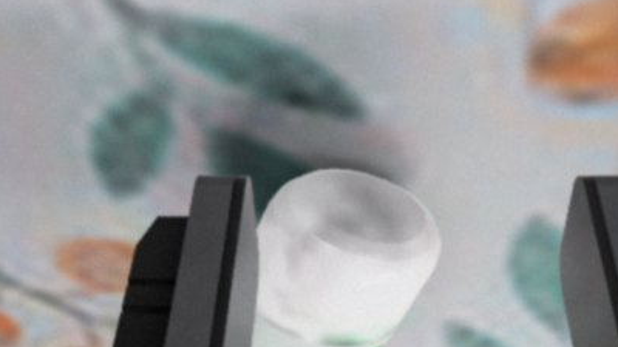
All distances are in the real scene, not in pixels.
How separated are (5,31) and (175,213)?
58 mm

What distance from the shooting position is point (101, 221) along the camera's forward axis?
0.776 ft

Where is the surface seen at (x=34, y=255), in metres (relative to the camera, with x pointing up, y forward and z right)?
(-0.019, 0.246, -0.064)

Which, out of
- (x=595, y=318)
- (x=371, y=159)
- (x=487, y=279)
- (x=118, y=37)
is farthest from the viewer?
(x=487, y=279)

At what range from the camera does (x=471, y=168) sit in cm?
21.9

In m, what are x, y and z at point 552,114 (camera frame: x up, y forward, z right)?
(0.012, 0.207, 0.049)

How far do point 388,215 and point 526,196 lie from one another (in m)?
0.038

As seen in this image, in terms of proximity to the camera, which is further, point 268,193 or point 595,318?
point 268,193

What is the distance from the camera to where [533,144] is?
0.213 m

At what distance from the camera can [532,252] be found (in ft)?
0.782

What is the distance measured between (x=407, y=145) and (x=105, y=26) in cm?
6.6

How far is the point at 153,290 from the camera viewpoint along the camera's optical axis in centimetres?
12.8

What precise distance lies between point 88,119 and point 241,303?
0.094 meters

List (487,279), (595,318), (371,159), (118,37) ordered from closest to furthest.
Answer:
(595,318) → (118,37) → (371,159) → (487,279)

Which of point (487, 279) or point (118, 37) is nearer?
point (118, 37)

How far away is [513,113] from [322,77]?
0.130ft

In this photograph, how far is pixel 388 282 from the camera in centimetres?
20.4

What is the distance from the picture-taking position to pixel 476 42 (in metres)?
0.195

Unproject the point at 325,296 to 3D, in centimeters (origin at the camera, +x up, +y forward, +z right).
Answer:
(-2.5, 20.6, 0.3)

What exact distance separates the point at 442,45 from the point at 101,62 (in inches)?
2.61

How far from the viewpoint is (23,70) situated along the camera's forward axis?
205 mm

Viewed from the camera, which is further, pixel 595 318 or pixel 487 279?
pixel 487 279

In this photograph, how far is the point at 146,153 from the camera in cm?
22.0
